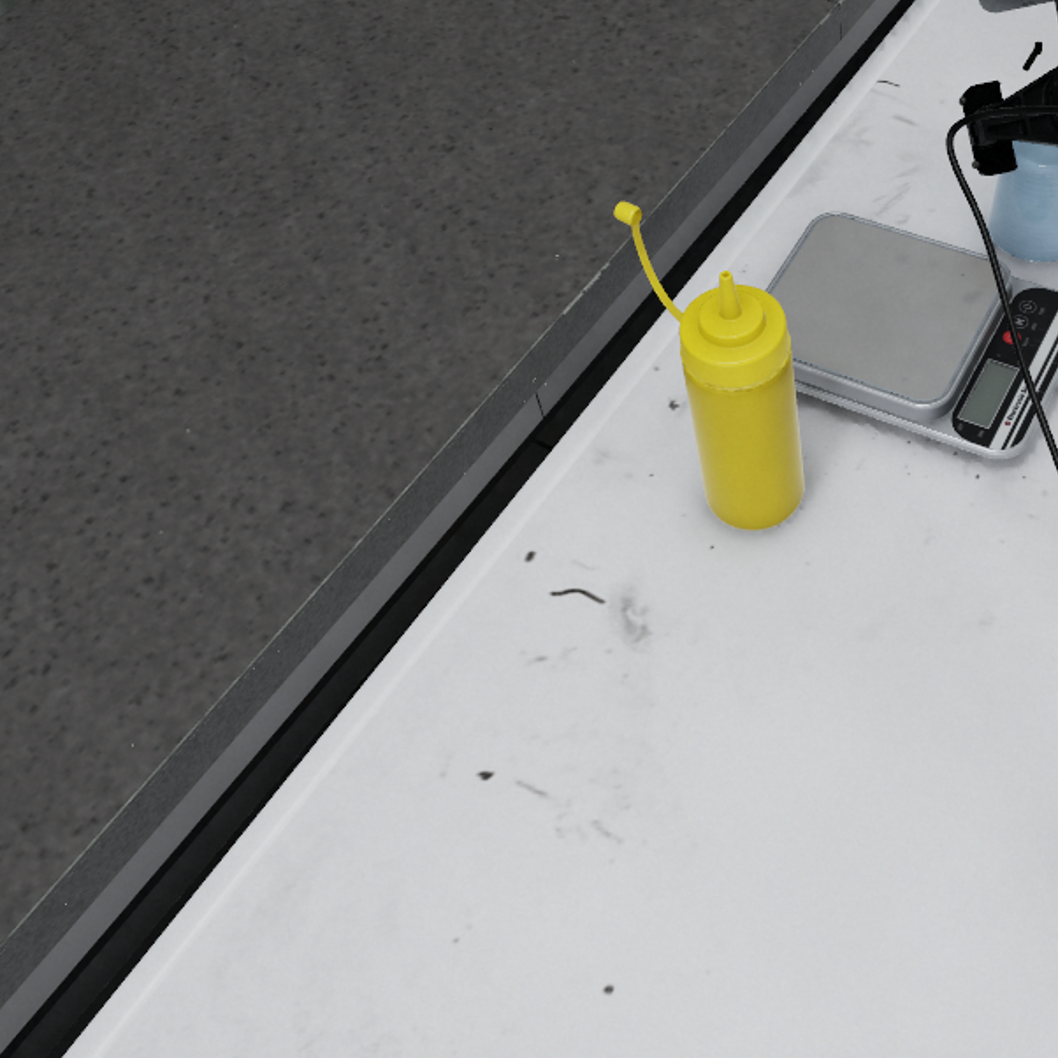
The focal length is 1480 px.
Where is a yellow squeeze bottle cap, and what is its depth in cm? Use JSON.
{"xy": [756, 340], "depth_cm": 79.9}
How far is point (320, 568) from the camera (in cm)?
81.9
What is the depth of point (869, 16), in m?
1.180
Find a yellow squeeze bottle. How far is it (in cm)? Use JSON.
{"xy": [749, 498], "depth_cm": 88.8}
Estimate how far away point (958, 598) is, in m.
0.877
